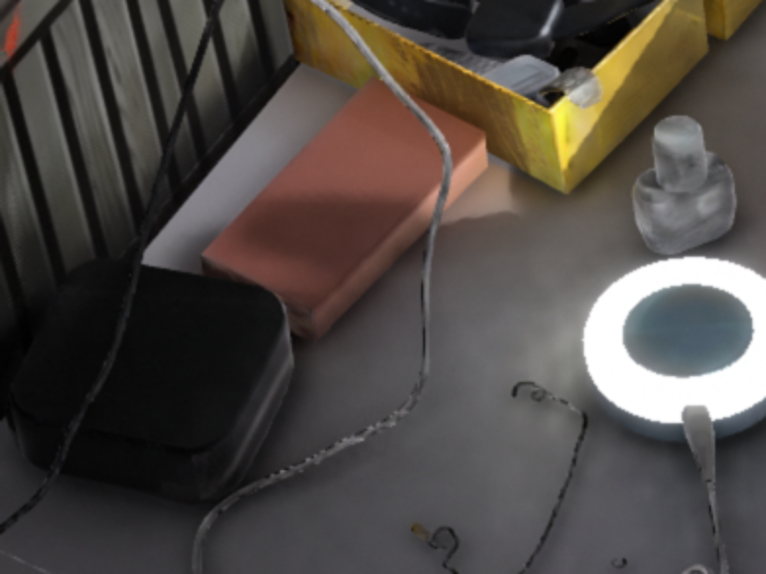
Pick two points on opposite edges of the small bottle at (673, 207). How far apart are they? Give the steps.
Actual size: about 4.2 cm
Endpoints: (636, 220), (734, 188)
Apparent size = sqrt((734 - 636)^2 + (220 - 188)^2) = 103 px
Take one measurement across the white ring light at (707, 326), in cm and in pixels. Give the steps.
Actual size: about 8.2 cm
Endpoints: (625, 426), (754, 272)
Apparent size = sqrt((754 - 625)^2 + (426 - 272)^2) = 201 px
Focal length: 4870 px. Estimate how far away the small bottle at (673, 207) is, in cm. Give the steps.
Distance = focal length * actual size / apparent size = 4870 * 4.2 / 103 = 198.6 cm
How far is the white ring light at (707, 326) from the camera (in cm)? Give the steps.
Distance = focal length * actual size / apparent size = 4870 * 8.2 / 201 = 198.7 cm
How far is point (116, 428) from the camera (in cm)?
190.7
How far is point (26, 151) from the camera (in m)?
1.94
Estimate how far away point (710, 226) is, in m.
1.99
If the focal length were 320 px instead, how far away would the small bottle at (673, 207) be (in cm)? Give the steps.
Distance = focal length * actual size / apparent size = 320 * 4.2 / 103 = 13.0 cm
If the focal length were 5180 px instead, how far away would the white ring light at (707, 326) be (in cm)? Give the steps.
Distance = focal length * actual size / apparent size = 5180 * 8.2 / 201 = 211.3 cm
